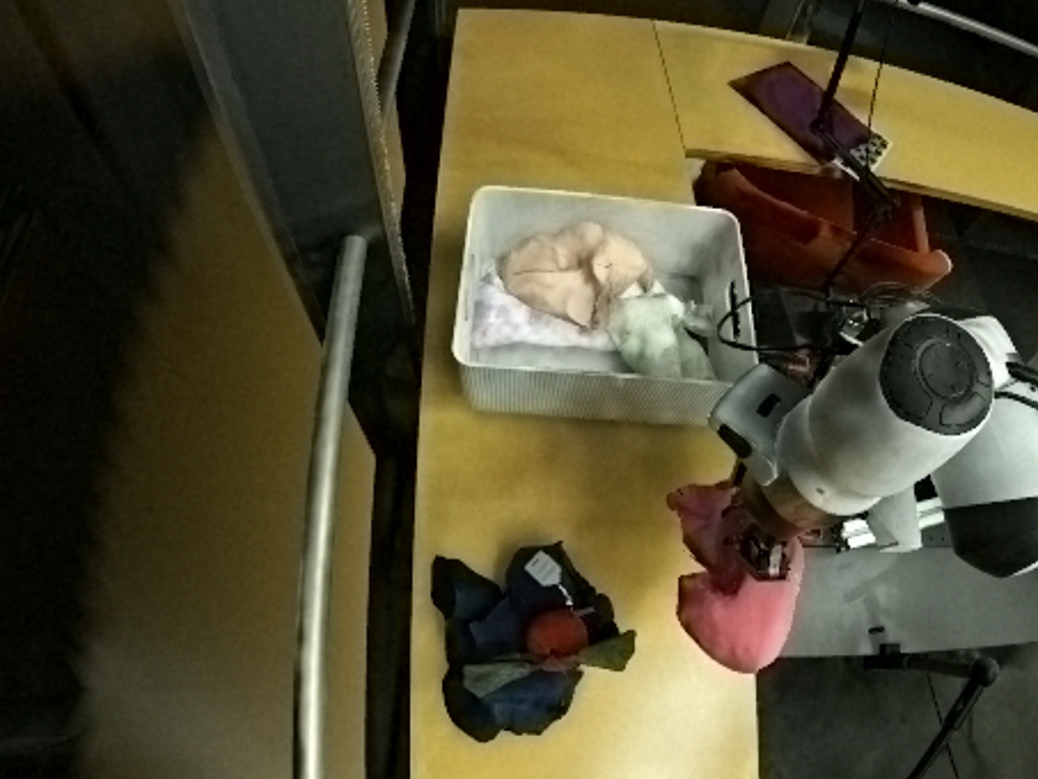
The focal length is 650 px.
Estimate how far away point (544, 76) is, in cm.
121.3
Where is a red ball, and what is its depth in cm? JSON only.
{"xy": [557, 642], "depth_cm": 72.1}
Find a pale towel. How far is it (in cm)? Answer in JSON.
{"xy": [645, 317], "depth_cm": 90.5}
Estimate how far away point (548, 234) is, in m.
0.965
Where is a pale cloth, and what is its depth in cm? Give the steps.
Position in the image: (585, 276)
Opposite edges: (554, 317), (600, 225)
Span in pixels = √((600 − 554)² + (317 − 225)²) = 103 px
Physical span ≈ 15.6 cm
Distance from the camera = focal length × physical span / span in pixels = 650 × 15.6 / 103 = 98.4 cm
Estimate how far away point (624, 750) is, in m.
0.760
